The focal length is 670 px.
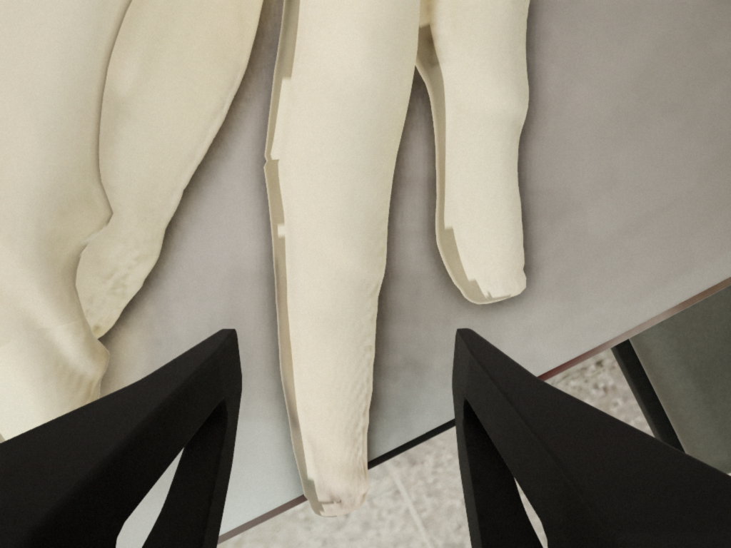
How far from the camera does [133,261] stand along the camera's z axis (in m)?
0.179

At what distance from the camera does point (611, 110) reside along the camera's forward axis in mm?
193

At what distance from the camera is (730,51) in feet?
0.632

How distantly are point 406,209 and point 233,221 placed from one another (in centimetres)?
5.0

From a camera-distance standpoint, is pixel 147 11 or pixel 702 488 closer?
pixel 702 488

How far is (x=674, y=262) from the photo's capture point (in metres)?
0.193

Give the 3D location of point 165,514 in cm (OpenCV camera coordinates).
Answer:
(-3.3, 4.0, 11.0)

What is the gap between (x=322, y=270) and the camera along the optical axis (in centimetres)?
17.2

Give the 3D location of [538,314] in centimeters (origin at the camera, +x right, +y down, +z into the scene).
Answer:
(5.0, 1.2, 19.3)

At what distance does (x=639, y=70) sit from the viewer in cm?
19.2

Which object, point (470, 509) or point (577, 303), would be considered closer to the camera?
point (470, 509)

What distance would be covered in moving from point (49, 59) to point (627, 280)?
16.2cm

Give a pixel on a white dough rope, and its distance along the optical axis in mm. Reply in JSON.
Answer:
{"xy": [323, 303], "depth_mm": 173}

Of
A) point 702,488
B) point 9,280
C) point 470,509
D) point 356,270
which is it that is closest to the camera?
point 702,488

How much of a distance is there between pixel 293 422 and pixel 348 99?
0.086 m

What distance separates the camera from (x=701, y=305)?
867 mm

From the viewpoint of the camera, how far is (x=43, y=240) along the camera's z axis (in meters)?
0.156

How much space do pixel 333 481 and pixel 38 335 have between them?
8.2 cm
